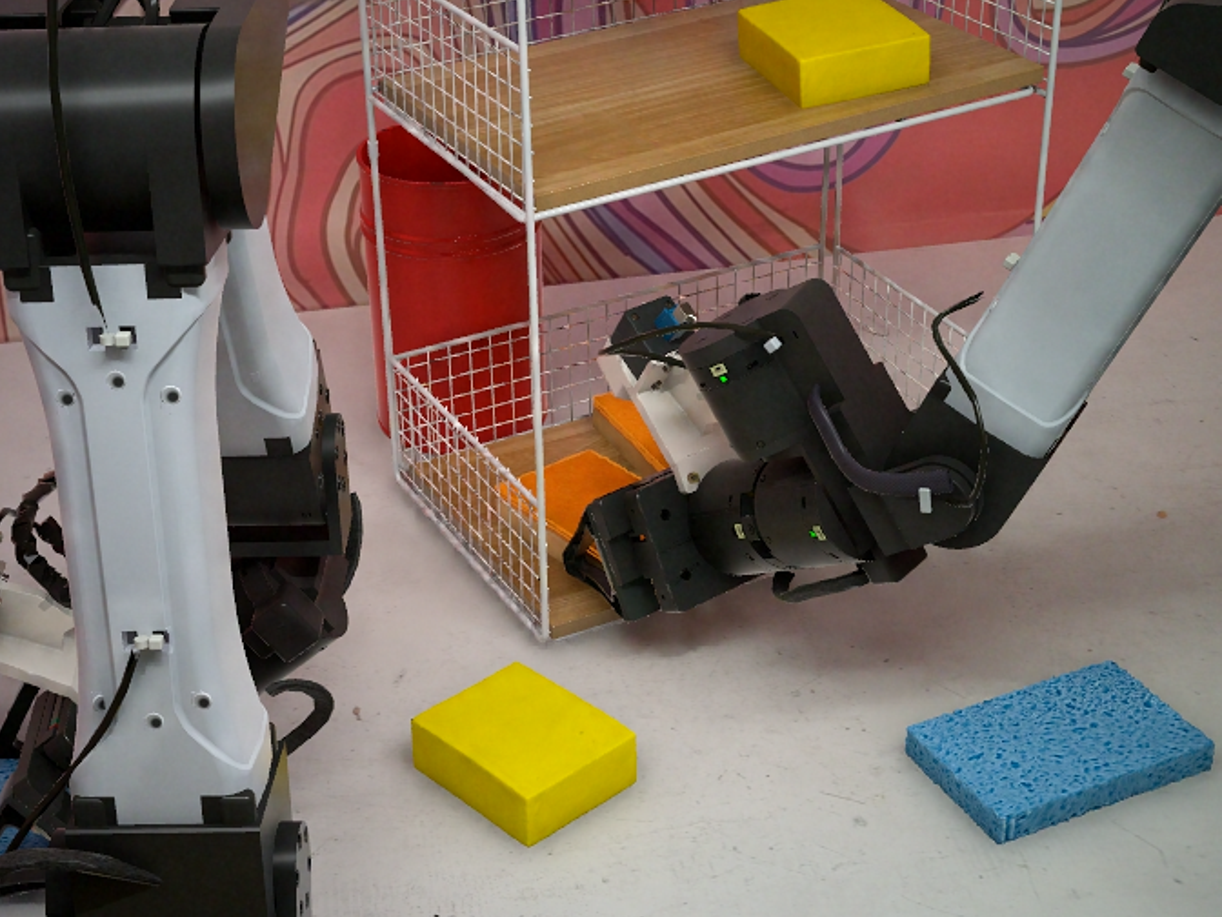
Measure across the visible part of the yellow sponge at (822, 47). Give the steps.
Physical span ≈ 9.2 cm
Endpoints: (747, 63), (919, 28)
Apparent span = √((919 − 747)² + (63 − 28)²) = 176 px
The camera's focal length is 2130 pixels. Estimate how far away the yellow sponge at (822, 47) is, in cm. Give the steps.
Distance = focal length × physical span / apparent span = 2130 × 9.2 / 176 = 111.3 cm
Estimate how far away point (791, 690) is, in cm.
105.5
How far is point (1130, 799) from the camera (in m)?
0.97
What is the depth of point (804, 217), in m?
1.52
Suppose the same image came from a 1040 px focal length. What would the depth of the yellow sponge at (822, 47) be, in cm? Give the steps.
Distance = focal length × physical span / apparent span = 1040 × 9.2 / 176 = 54.4 cm
